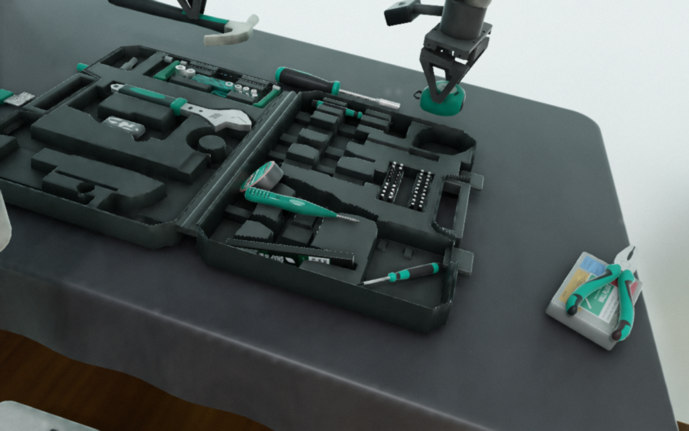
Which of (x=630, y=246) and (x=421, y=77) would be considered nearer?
(x=630, y=246)

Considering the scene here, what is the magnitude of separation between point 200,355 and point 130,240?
0.14m

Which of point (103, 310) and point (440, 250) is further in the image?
point (440, 250)

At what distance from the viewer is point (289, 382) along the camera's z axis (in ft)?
1.68

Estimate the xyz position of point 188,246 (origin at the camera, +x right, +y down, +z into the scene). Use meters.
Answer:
(-0.164, 0.032, 0.589)

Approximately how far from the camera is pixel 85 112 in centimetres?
69.5

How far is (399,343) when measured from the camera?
53.4 centimetres

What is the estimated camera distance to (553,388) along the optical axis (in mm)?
521

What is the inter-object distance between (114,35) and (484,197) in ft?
2.19

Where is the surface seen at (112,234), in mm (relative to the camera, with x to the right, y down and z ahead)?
(-239, 20, 578)

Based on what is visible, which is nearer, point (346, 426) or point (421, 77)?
point (346, 426)

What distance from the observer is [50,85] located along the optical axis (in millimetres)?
787

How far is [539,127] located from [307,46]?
1.430 ft

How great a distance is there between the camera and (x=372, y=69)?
99.8 centimetres

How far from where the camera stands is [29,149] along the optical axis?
65.1cm

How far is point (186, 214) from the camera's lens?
58.3 cm

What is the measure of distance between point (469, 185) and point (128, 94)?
46.3 cm

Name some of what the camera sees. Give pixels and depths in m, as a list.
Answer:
- green handled combination pliers [622, 269]: 0.623 m
- adjustable wrench [244, 123]: 0.731 m
- green tape measure [455, 106]: 0.830 m
- screwdriver [418, 269]: 0.587 m
